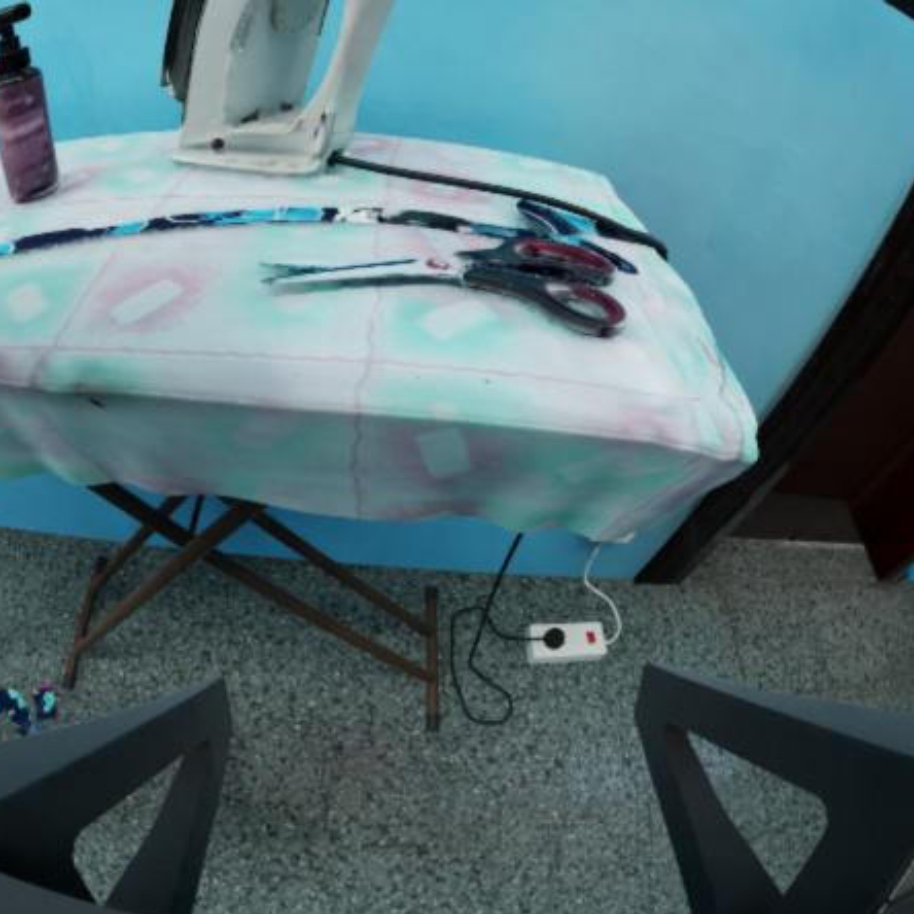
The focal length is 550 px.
Question: In a straight line, how far is the scissors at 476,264 from the fingertips? Report lengths in m.
Answer: About 0.238 m

Question: Self-check: in my camera frame, up or down to aim at the purple spray bottle at 21,101?
Answer: Up

Question: Could you tell me how far to the left or right the black iron cord at 647,239 is from the fingers? Report lengths in m.
Answer: 0.167 m to the right

